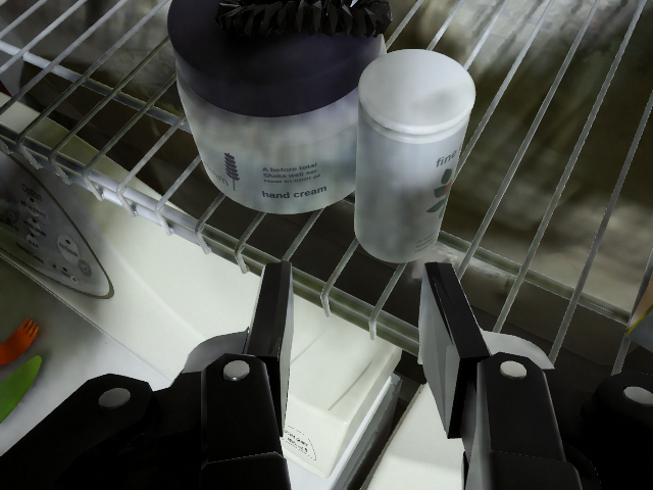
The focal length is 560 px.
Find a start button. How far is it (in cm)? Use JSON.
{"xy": [70, 248], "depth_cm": 53.9}
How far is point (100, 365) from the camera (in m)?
0.570
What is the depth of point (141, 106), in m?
0.328
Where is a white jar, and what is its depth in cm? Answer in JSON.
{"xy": [299, 182], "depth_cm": 25.5}
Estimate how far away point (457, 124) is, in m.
0.190
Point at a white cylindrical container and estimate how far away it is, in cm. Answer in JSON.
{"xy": [431, 133], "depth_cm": 18.7}
